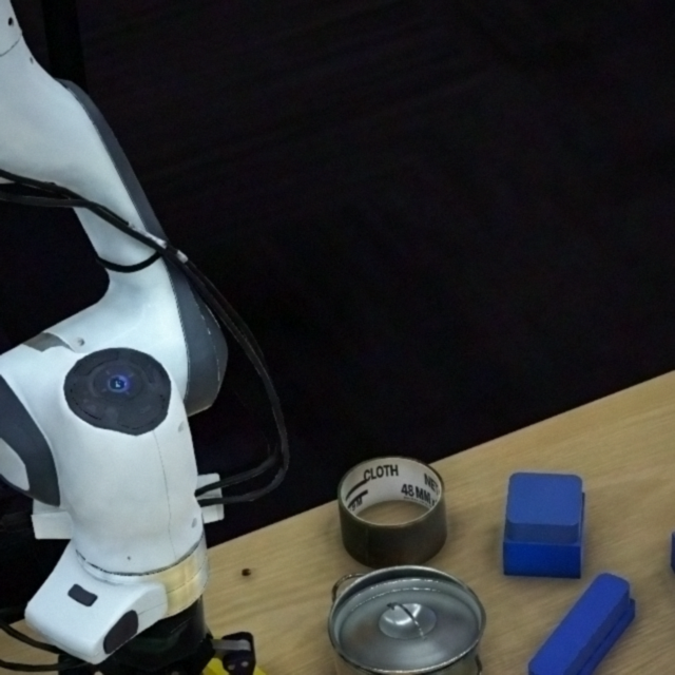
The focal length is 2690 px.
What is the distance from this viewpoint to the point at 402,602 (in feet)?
6.880

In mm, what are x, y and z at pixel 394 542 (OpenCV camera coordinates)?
(47, 166, 2181)

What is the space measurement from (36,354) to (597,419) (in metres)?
0.686

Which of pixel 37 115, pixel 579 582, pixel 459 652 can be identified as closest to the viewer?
pixel 37 115

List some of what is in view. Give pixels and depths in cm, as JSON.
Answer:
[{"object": "long blue toy block", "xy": [605, 613], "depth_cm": 210.1}, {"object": "pot lid", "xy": [372, 618], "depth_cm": 208.5}, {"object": "square blue block", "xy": [531, 546], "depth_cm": 216.8}, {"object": "metal pot", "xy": [373, 576], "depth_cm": 212.4}]

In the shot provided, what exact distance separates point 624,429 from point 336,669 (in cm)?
37.7

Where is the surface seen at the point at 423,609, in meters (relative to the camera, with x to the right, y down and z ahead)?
(0.067, 0.211, 2.090)

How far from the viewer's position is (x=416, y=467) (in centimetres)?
223.2

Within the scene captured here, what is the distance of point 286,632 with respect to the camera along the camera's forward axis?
2.157 meters

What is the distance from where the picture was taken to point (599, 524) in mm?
2231

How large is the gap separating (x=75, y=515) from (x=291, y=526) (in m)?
0.490

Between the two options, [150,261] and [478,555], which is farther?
[478,555]

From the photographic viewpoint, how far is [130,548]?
69.61 inches

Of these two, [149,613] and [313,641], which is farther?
[313,641]

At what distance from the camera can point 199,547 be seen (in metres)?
1.803

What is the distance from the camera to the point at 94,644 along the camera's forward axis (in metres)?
1.766

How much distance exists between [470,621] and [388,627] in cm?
6.4

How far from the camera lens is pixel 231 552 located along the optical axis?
2229 mm
